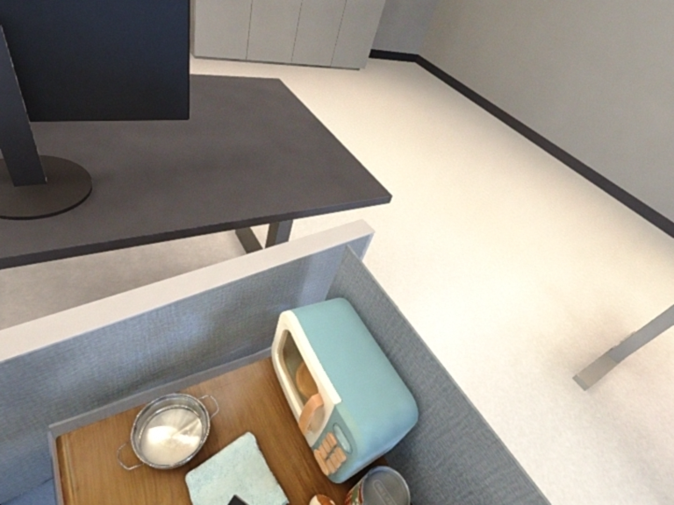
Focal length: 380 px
(1) Does the silver metal pot @ (175, 444) appear closer to the camera than point (574, 427) in this picture? Yes or no?
Solution: Yes.
(2) What is the distance between the camera and point (148, 252)? Use cm. No need to be exact. Digits only.
Solution: 162
(3) Estimate how far from the lens point (447, 413) is. Use cm. No need to be exact. Digits only.
Solution: 47
